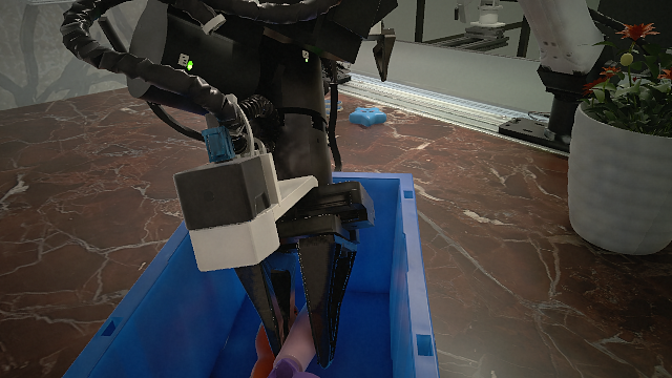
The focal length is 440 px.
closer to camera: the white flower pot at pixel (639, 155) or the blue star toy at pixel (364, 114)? The white flower pot.
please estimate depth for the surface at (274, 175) 21.1 cm.
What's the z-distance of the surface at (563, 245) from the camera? 44.0 cm.
